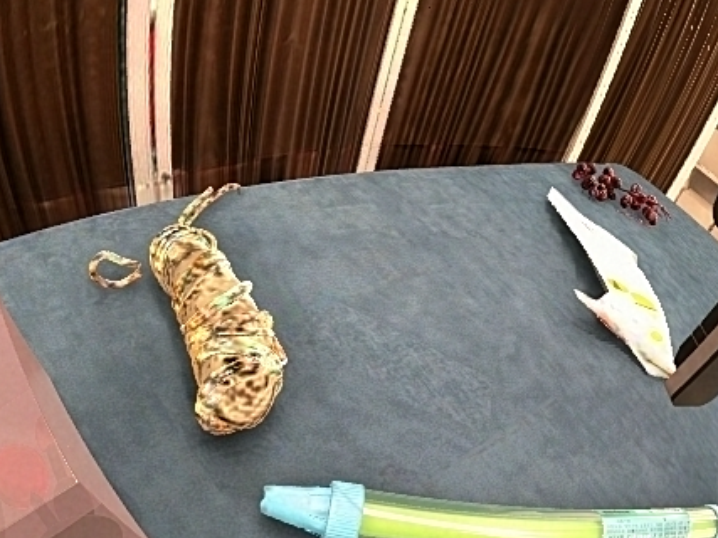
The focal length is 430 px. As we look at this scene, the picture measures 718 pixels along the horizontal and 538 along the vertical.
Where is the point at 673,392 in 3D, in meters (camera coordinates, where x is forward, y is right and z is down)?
(0.094, 0.089, 0.032)

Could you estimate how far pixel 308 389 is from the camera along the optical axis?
245 mm

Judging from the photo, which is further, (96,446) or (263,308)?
(263,308)

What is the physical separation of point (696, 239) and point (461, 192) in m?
0.509

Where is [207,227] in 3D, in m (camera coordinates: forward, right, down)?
(0.341, -0.126, -0.036)

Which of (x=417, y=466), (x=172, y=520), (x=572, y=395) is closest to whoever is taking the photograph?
(x=172, y=520)

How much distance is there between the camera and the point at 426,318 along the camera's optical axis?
0.310 m

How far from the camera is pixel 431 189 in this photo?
0.467 metres

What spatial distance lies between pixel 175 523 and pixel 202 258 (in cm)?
15.0

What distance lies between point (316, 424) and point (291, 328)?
0.072m

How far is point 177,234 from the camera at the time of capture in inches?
10.45

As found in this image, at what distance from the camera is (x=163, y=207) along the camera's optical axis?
1.156ft

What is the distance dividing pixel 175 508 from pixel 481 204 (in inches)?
16.49

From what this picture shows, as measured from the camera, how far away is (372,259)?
0.350 meters

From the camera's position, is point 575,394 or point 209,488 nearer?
point 209,488

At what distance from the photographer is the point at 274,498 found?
0.554 ft

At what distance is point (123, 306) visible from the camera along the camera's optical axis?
26.2 cm
